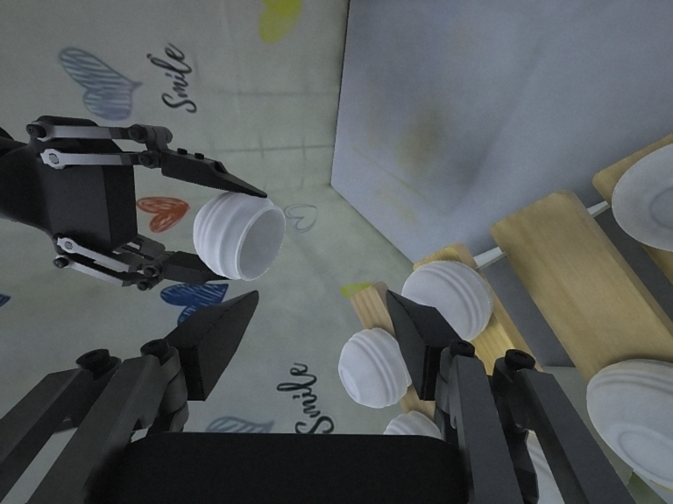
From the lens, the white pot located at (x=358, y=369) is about 0.187 m away.
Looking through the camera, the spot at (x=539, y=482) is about 0.142 m away.
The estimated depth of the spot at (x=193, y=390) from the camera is 0.079 m.
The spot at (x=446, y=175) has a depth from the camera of 0.323 m.
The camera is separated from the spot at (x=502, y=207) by 0.278 m.
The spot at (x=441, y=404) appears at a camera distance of 0.070 m.
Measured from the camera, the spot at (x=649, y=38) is 0.167 m away.
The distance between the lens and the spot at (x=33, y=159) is 0.138 m.
